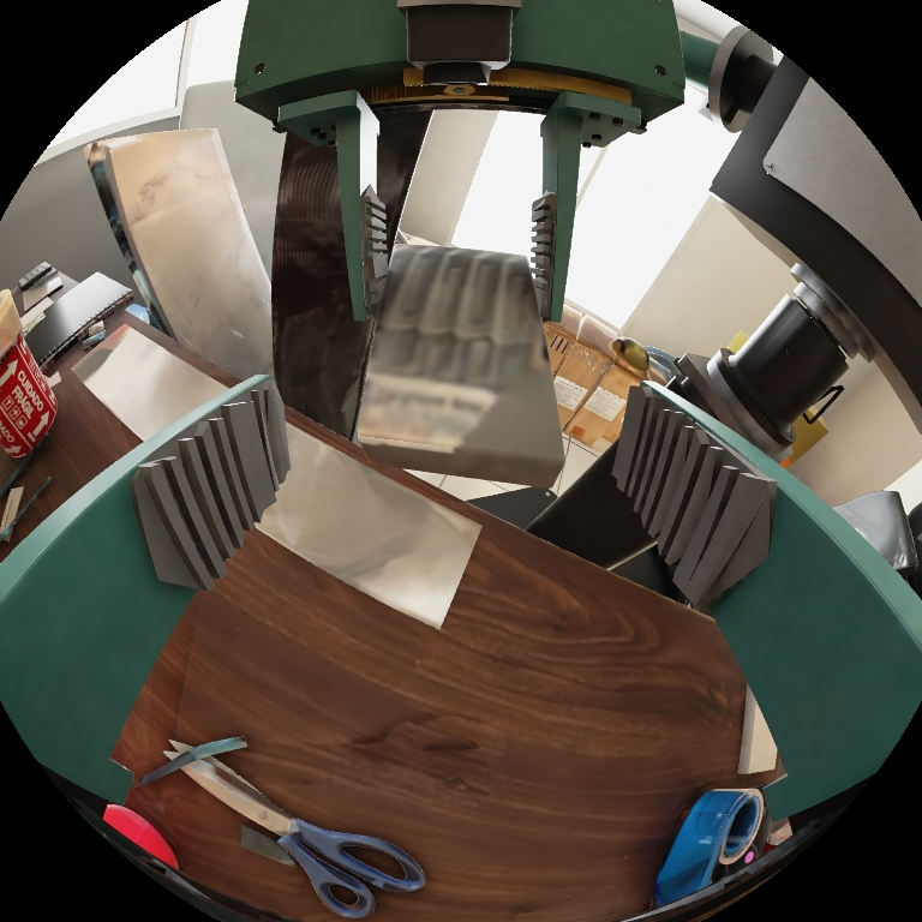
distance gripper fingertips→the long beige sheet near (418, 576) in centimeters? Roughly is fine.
That's about 22 centimetres.
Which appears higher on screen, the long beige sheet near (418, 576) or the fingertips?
The fingertips are higher in the picture.
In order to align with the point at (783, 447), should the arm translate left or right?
Right.
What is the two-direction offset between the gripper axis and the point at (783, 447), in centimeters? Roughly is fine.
The gripper should go 34 centimetres right and 8 centimetres down.
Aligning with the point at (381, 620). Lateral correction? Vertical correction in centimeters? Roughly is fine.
About 6 centimetres left and 19 centimetres down.
